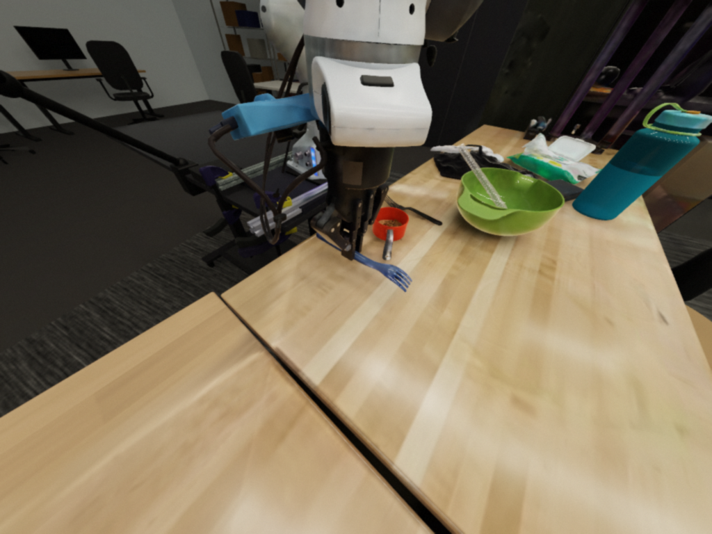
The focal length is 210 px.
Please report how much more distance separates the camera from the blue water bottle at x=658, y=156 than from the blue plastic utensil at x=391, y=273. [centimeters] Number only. 11.7
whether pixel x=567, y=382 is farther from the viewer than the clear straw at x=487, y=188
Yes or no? no
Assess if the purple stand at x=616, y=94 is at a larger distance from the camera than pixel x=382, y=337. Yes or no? yes
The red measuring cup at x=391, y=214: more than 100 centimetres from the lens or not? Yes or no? no
